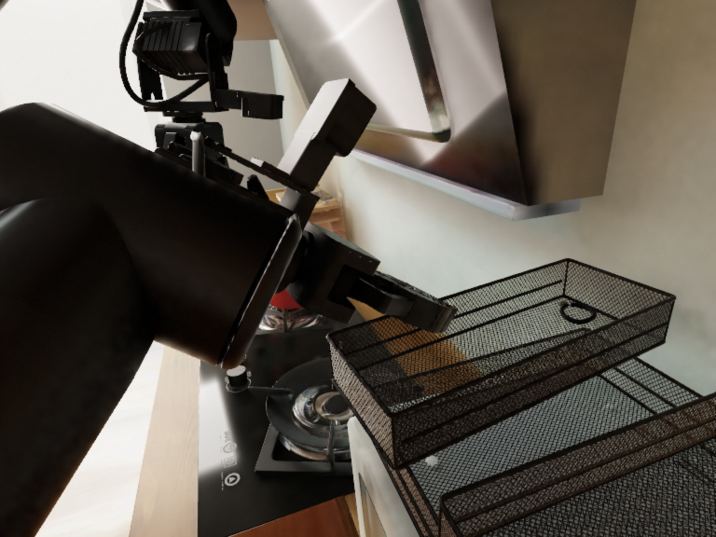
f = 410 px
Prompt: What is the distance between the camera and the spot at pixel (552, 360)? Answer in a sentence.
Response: The distance between the lens and the spot at pixel (552, 360) is 31.8 cm.

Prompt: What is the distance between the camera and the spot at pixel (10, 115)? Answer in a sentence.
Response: The distance between the lens and the spot at pixel (10, 115) is 15.2 cm.

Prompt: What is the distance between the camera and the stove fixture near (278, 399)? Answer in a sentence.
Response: The distance between the lens and the stove fixture near (278, 399) is 72.2 cm.

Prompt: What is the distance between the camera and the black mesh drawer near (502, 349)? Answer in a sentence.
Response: The distance between the lens and the black mesh drawer near (502, 349) is 39.4 cm.

